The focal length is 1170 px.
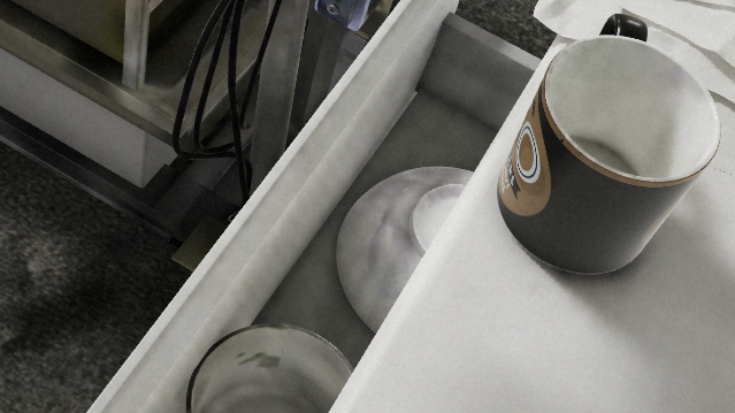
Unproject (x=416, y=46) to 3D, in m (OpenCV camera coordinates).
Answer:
(0.035, -0.114, 0.826)

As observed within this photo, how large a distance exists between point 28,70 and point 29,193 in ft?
0.673

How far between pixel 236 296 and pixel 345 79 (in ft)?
0.504

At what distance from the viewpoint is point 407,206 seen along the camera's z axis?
0.808 meters

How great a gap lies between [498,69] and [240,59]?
0.582 metres

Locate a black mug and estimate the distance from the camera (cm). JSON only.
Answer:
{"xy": [571, 182], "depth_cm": 55.3}

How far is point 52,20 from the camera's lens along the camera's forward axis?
4.473 ft

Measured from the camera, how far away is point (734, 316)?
0.614 meters

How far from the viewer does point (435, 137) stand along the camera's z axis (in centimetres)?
90.0

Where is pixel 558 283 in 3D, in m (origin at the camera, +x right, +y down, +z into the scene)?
(0.099, 0.040, 0.604)

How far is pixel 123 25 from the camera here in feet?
4.275

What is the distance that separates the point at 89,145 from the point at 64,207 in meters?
0.120

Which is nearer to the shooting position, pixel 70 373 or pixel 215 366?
pixel 215 366

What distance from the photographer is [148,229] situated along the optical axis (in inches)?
63.53

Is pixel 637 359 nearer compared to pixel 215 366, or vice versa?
pixel 637 359

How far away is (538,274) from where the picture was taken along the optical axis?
605mm

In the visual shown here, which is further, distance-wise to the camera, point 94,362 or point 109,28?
point 94,362

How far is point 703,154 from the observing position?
566 mm
